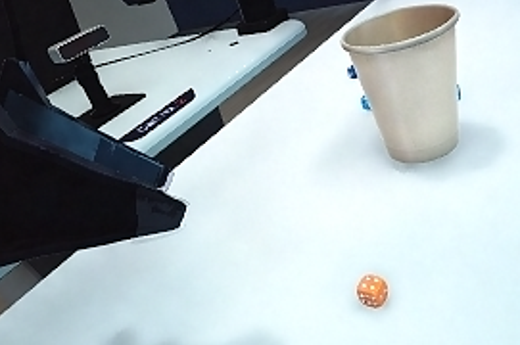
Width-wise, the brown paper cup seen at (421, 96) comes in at 6.2cm.
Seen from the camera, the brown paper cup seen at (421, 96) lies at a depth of 31.3cm.
